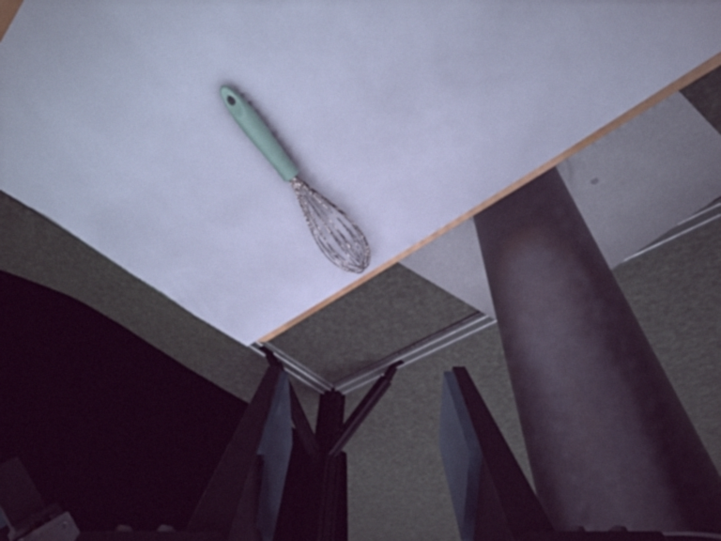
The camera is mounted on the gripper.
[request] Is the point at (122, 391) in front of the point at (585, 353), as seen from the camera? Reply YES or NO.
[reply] NO
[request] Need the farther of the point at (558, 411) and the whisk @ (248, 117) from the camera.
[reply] whisk @ (248, 117)
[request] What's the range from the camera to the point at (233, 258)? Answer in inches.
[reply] 27.4
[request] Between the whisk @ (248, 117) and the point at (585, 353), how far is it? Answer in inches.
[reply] 17.2
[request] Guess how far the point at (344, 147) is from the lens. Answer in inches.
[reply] 22.4
